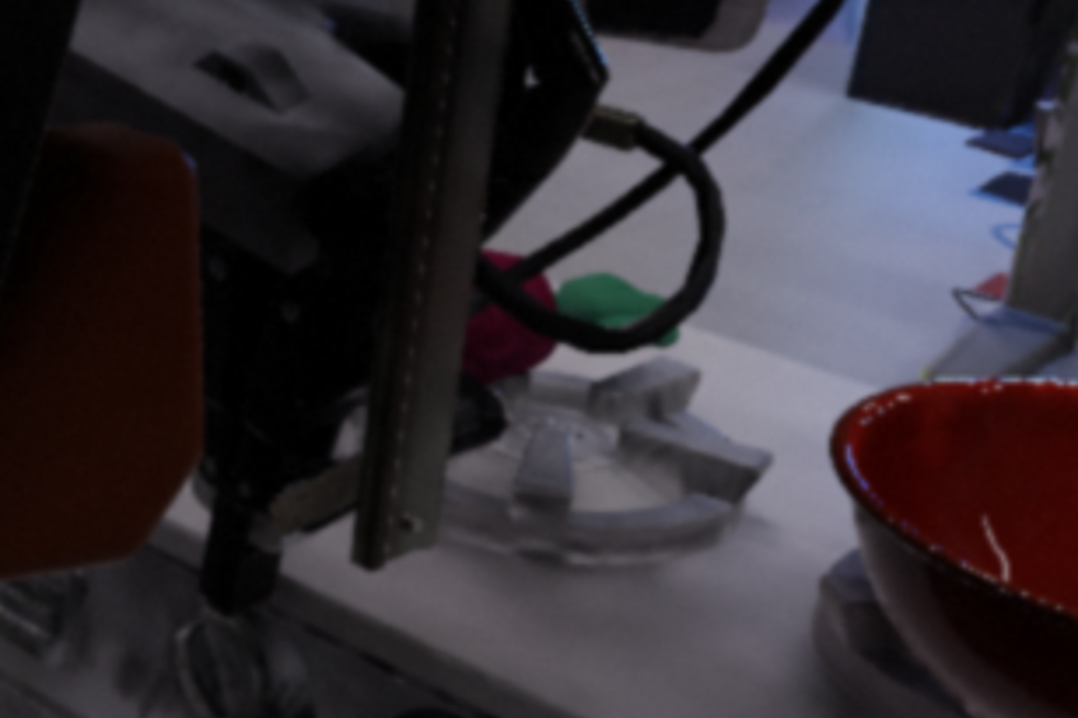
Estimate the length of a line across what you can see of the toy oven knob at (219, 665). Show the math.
Actual span ≈ 2.8 cm
Endpoints: (175, 665), (268, 665)
Apparent span = 268 − 175 = 93 px
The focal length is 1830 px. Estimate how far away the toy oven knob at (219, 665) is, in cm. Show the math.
Distance from the camera = focal length × actual span / apparent span = 1830 × 2.8 / 93 = 55.1 cm
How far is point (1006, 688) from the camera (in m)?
0.400
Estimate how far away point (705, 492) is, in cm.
57.5
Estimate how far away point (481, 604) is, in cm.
52.0
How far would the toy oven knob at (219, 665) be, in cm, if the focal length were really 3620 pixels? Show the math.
Distance from the camera = focal length × actual span / apparent span = 3620 × 2.8 / 93 = 109.0 cm
